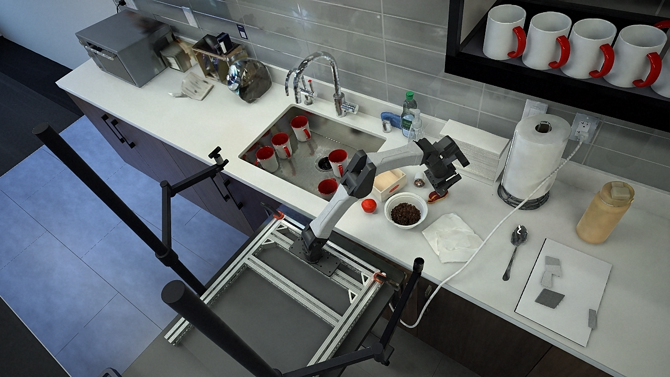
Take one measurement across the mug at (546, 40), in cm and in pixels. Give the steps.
Real size ≈ 9.5 cm
Edges: (527, 36), (570, 46)
Apparent size = √((570 − 527)² + (46 − 36)²) = 44 px
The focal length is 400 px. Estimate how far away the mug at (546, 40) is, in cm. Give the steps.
Distance = focal length × real size ÷ apparent size = 400 × 9.5 ÷ 44 = 86.4 cm
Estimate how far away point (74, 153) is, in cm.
91.3
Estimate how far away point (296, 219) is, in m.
1.64
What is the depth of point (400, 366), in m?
2.01
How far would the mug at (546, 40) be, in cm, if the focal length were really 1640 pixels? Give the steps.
Distance = focal length × real size ÷ apparent size = 1640 × 9.5 ÷ 44 = 354.1 cm
